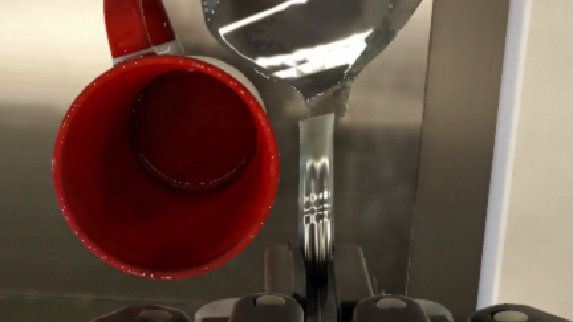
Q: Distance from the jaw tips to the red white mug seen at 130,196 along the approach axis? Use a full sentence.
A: In the pointing direction, the distance still to close between the jaws and the red white mug seen at 130,196 is 8.7 in.
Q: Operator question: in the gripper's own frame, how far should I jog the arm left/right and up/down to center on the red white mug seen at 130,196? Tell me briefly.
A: You'd move 3.0 in to the left and 1.4 in down.
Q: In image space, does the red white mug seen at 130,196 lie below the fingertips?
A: No.
